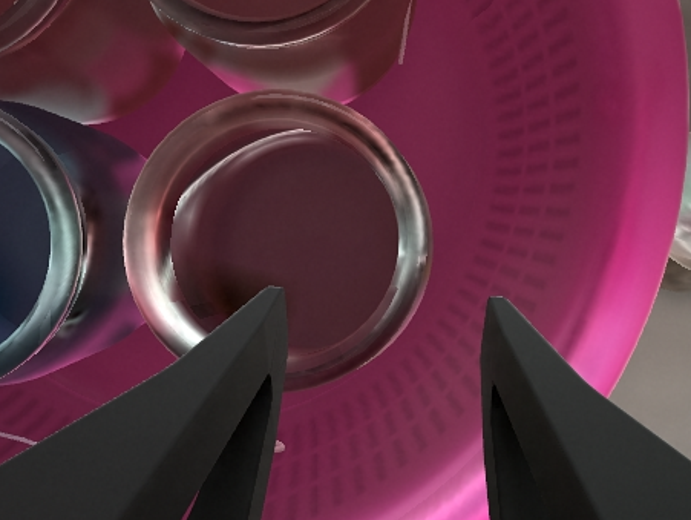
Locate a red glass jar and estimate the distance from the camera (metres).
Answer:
(187, 256), 0.226 metres

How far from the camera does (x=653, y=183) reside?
17.6cm

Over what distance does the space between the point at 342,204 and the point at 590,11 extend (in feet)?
0.367

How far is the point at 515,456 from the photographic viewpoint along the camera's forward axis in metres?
0.103

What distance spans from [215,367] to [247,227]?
18.0cm

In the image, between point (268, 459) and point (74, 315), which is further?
point (74, 315)

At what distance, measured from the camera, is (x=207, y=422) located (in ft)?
0.255

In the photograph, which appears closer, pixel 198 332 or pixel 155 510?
pixel 155 510

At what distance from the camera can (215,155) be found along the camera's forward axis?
21.3 cm

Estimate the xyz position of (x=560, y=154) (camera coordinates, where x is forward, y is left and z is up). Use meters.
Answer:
(0.211, -0.067, 0.033)

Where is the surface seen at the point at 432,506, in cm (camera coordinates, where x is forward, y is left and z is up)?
(18.4, -2.3, -6.5)

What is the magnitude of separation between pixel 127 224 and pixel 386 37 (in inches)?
3.69

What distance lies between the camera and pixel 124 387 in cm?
27.7

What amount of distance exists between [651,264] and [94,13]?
0.168m

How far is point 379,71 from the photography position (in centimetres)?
23.7

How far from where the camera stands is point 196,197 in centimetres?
22.4

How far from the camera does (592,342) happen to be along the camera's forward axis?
17.9 cm

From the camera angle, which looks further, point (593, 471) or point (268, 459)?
point (268, 459)
